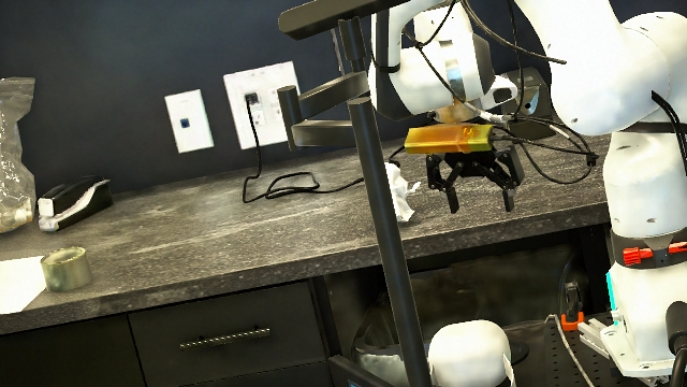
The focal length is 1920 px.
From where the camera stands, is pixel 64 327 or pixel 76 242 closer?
pixel 64 327

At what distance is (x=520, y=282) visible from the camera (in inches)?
136.52

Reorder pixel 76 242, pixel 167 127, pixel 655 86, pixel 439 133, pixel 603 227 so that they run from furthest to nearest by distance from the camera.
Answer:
1. pixel 167 127
2. pixel 76 242
3. pixel 603 227
4. pixel 439 133
5. pixel 655 86

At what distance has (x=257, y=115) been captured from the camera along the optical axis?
3662 mm

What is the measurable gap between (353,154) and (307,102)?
133.9cm

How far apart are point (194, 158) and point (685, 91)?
1.537 meters

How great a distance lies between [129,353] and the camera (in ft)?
10.397

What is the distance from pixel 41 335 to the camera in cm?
317.4

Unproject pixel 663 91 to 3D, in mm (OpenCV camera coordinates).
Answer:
(384, -122, 2303)

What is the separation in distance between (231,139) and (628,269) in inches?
57.43

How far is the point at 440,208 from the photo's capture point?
3.170m

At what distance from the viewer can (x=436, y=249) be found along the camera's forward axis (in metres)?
3.054

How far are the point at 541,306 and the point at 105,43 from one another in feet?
3.166

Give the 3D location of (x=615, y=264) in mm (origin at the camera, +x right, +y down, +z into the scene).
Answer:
(341, 89, 2404)

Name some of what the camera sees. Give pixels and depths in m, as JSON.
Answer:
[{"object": "black power cord", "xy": [296, 189], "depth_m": 3.438}, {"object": "round green container", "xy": [62, 261], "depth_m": 3.184}]

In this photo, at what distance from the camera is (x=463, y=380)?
243.9cm

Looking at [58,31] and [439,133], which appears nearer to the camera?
[439,133]

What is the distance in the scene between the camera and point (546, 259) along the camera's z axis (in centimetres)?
346.0
